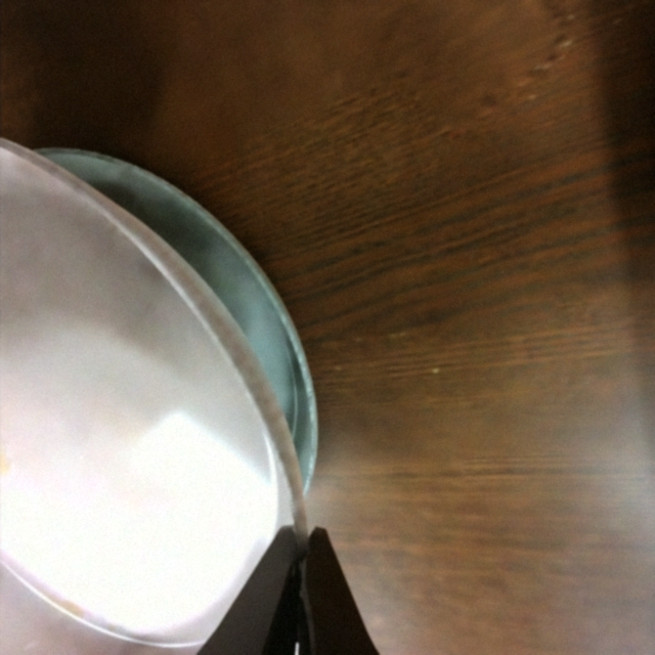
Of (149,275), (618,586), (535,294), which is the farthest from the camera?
(618,586)

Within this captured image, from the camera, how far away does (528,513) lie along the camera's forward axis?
132 mm

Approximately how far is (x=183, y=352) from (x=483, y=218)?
0.096 m

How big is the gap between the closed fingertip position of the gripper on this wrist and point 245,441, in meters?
0.029

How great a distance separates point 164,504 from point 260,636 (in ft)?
0.244

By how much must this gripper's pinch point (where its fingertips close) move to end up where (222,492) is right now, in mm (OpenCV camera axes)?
(-24, -4, 19)

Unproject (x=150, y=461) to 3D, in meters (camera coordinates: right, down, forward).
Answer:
(-0.052, 0.040, 0.104)

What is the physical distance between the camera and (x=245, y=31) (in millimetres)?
111

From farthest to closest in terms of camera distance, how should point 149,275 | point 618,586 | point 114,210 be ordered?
1. point 618,586
2. point 149,275
3. point 114,210

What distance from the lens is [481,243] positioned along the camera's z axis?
11.0 centimetres

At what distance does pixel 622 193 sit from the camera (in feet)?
0.319

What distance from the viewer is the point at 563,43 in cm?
9.2

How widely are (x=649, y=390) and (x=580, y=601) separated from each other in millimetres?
91

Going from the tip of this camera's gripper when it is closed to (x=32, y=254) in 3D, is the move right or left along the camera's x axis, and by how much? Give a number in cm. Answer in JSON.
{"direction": "left", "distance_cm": 7.6}

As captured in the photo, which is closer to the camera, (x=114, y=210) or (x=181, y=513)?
(x=114, y=210)

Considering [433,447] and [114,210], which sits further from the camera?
[433,447]

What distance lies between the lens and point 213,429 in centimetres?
9.4

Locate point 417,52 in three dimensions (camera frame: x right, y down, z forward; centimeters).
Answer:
(2.6, -7.9, 10.1)

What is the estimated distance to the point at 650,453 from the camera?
0.114 metres

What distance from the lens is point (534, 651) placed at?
0.149 meters

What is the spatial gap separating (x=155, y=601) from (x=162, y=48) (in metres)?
0.189

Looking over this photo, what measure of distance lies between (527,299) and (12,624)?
0.740ft

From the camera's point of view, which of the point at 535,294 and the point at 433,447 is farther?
the point at 433,447

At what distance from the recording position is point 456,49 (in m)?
0.098

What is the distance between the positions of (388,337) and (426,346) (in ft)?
0.045

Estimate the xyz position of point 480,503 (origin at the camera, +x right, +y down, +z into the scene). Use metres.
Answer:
(0.059, 0.068, 0.136)

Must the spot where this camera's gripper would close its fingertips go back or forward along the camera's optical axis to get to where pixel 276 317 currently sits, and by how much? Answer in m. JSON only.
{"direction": "forward", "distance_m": 0.051}
